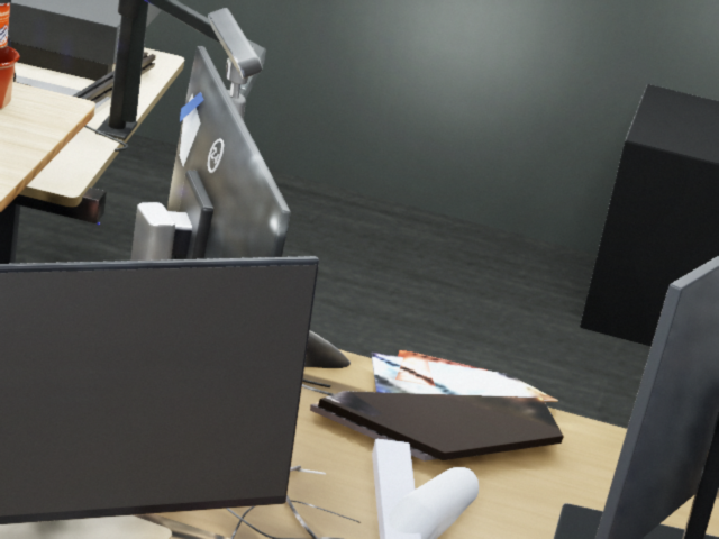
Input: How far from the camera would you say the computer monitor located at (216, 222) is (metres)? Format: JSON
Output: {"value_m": 2.5}
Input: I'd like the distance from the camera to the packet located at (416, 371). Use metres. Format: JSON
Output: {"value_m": 3.0}
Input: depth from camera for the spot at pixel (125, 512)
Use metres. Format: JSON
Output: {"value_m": 2.4}
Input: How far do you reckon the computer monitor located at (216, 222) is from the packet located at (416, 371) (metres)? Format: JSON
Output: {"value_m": 0.6}
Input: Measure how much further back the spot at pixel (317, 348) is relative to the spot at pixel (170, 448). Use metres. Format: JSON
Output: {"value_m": 0.6}
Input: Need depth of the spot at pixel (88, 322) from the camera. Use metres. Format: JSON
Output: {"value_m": 2.2}
